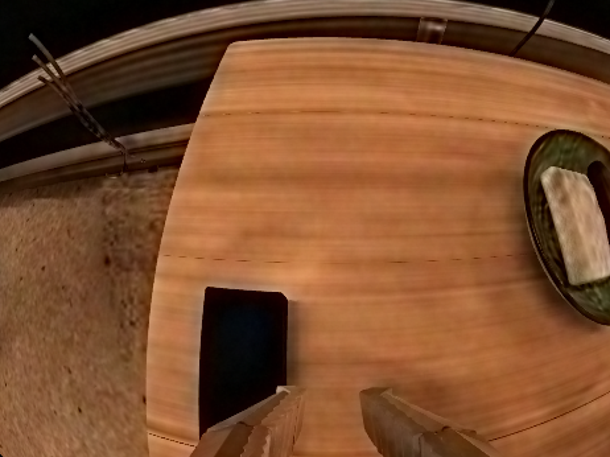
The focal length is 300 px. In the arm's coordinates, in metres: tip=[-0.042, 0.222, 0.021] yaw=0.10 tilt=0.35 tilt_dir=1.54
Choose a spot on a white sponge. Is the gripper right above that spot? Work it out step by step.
White sponge: pixel (575, 194)
Where the gripper would land: (338, 380)
Offset right in the picture ≈ 0.208 m
Offset up in the picture ≈ 0.133 m
Picture right, in the arm's axes = (cos(yaw), sin(yaw)) = (cos(0.10), sin(0.10)) = (0.995, 0.100)
Picture up, in the arm's axes = (-sin(yaw), cos(yaw)) = (-0.100, 0.995)
Move = offset right × picture right + offset up × picture up = 0.208 × (0.995, 0.100) + 0.133 × (-0.100, 0.995) = (0.194, 0.153) m
New position = tip + move = (-0.042, 0.222) + (0.194, 0.153) = (0.152, 0.375) m
Length of the move = √(0.194² + 0.153²) = 0.247 m
Lined up (within 0.02 m)? 0.247 ≥ 0.02, so no
